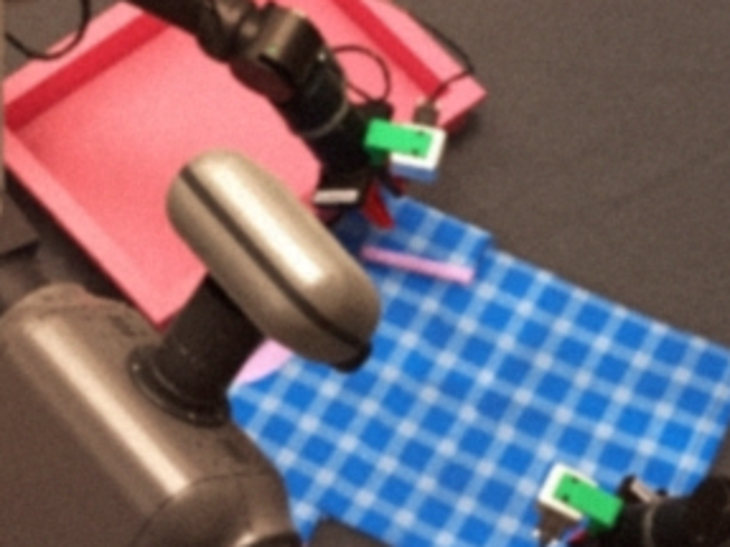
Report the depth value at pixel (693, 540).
It's about 13.2 feet away.
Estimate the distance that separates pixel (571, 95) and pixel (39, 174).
Just about 1.6 feet.
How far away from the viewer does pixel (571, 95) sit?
That's 15.1 feet.
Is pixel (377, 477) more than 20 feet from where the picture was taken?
No
